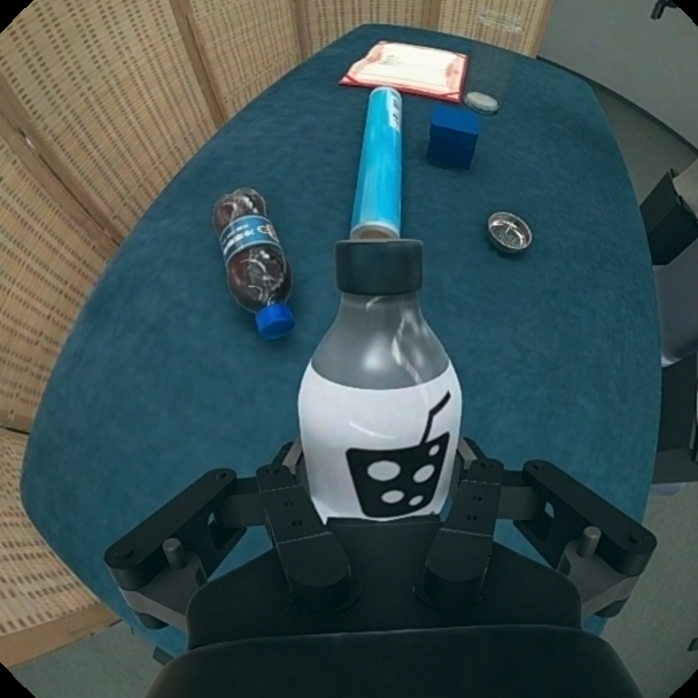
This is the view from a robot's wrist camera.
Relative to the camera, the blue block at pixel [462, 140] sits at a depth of 32 centimetres.
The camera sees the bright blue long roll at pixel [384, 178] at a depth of 29 centimetres.
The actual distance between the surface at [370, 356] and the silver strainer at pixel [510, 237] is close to 31 centimetres.
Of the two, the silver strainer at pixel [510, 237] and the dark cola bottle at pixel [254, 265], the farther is the silver strainer.
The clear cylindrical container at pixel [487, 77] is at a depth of 34 centimetres.
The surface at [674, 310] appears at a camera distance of 39 centimetres.
